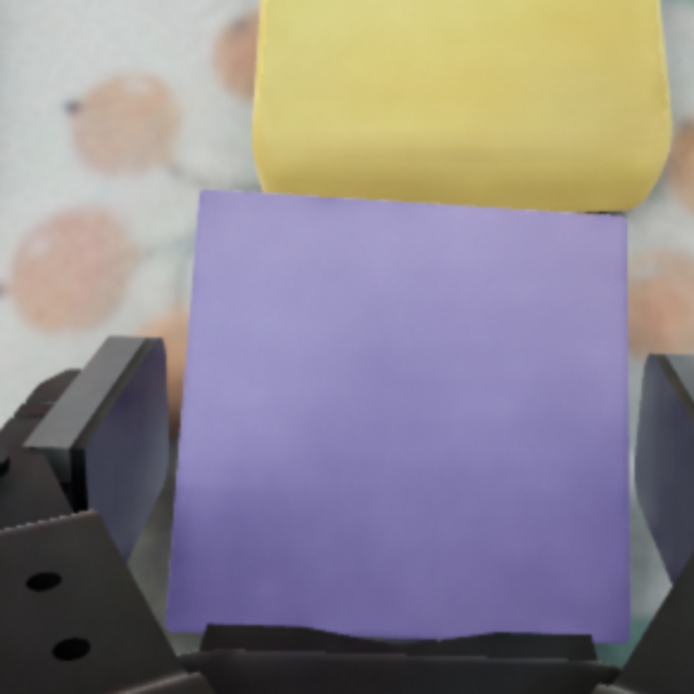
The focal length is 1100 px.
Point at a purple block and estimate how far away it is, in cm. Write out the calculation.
Position in the image: (493, 424)
Edge pixels: (180, 411), (629, 422)
Size in pixels = √((629 − 180)² + (422 − 411)²) = 449 px
True size ≈ 5.2 cm
Distance from the camera = focal length × true size / size in pixels = 1100 × 5.2 / 449 = 12.7 cm
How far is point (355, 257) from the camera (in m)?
0.13
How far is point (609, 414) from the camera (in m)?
0.13
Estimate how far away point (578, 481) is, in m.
0.13
